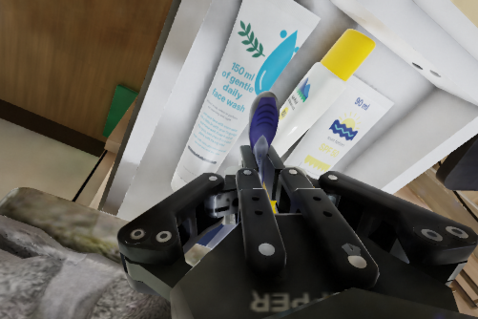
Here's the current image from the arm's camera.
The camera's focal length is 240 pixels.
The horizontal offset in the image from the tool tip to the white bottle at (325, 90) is 0.055 m to the right.
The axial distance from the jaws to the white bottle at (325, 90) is 0.035 m.
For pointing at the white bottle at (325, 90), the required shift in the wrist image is up.
